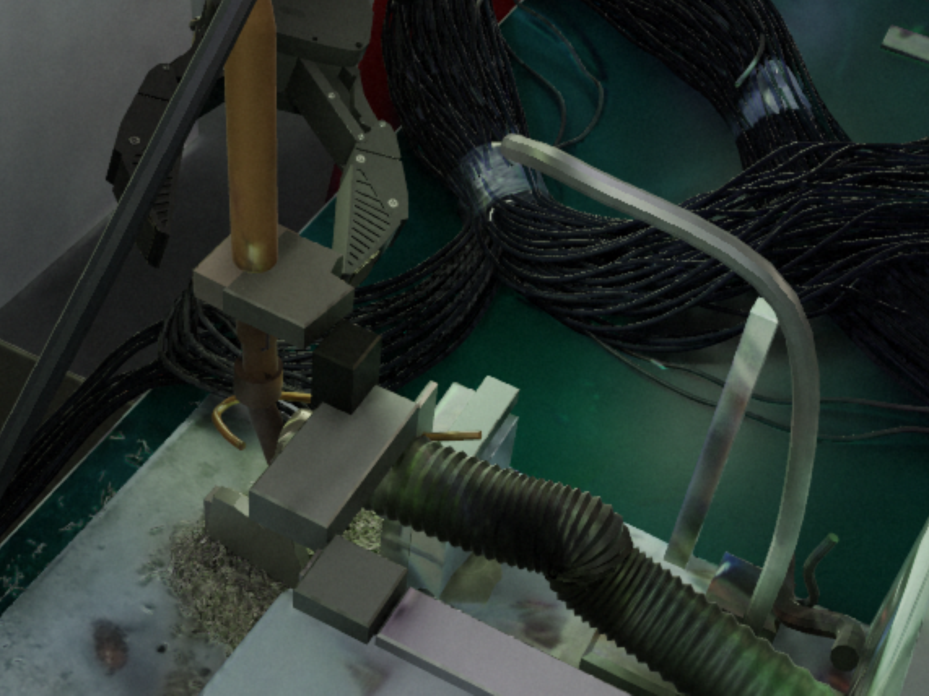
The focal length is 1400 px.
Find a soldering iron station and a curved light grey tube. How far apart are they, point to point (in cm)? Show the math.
Soldering iron station: at (365, 421), depth ≈ 52.5 cm
Curved light grey tube: at (802, 451), depth ≈ 47.9 cm
Difference across the image ≈ 15.6 cm
Depth difference = 52.5 - 47.9 = 4.6 cm
Straight-line distance = √(difference across the image² + depth difference²) = √(15.6² + 4.6²) = 16.3 cm
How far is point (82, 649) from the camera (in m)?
0.63
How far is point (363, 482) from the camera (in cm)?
50.9
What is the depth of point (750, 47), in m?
0.96
